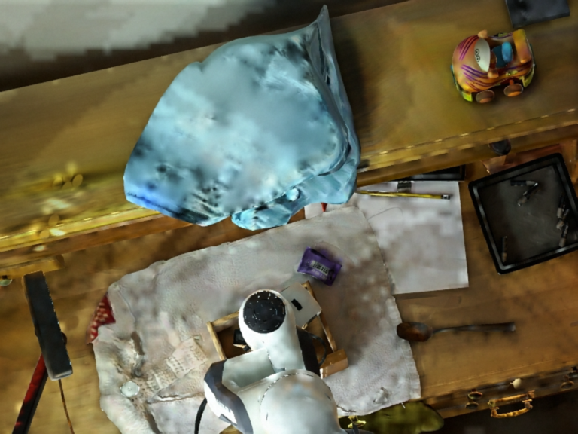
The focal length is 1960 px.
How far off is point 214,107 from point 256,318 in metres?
0.332

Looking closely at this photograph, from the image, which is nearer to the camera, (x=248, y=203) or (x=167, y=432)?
(x=248, y=203)

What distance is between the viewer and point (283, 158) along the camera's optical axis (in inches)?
116.88

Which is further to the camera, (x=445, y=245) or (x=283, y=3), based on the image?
(x=445, y=245)

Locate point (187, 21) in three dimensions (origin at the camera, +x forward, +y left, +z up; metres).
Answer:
(3.094, 0.161, 0.308)

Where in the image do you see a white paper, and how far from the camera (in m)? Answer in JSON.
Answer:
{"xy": [408, 224], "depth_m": 3.455}

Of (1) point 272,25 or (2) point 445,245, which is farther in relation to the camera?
(2) point 445,245

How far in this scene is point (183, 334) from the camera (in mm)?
3433

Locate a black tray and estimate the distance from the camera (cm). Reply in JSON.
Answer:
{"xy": [528, 230], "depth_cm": 342.6}

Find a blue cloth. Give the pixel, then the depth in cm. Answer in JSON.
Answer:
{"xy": [250, 142], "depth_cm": 298.1}

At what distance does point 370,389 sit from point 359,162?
1.688 ft

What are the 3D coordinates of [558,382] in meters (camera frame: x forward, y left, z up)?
(3.744, -0.514, -0.316)

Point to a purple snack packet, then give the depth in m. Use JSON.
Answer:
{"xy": [319, 266], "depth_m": 3.428}

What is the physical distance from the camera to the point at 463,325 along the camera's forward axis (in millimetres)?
3417

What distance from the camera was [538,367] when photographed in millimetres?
3397

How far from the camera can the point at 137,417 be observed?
337.9 centimetres

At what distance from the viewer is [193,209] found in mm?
2983

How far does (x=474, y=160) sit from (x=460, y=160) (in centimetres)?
2.2

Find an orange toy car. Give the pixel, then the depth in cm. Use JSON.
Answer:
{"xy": [498, 64], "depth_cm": 302.2}

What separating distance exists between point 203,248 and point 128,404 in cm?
30.9

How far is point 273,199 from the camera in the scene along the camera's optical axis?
2975 mm

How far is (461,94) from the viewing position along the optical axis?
3048mm
